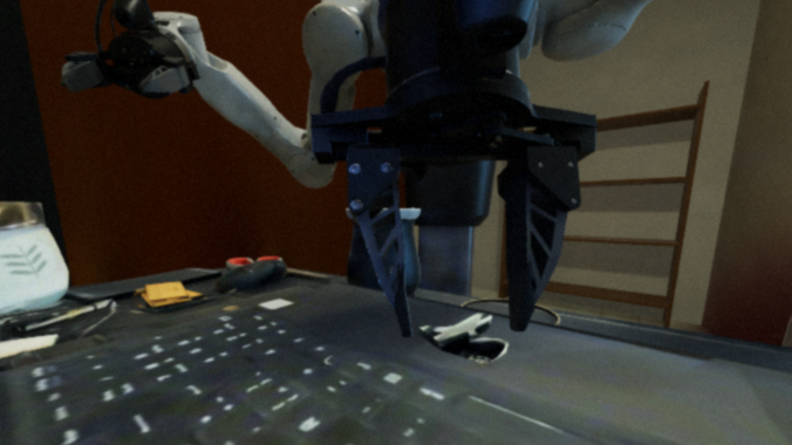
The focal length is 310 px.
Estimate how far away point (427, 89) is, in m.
0.132
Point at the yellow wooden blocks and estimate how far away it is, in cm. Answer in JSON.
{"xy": [177, 291], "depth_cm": 34.5}
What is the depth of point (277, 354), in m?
0.153
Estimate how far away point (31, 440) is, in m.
0.097
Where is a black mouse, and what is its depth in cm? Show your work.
Location: (250, 274)
Edges: (215, 287), (286, 265)
Size in the image = sqrt((286 - 215)**2 + (287 - 265)**2) = 74 px
Physical size ~ 9.1 cm
Depth = focal length * physical size / size in the image = 310 * 9.1 / 74 = 38.1 cm
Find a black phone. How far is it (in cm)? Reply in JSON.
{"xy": [191, 276], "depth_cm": 41.9}
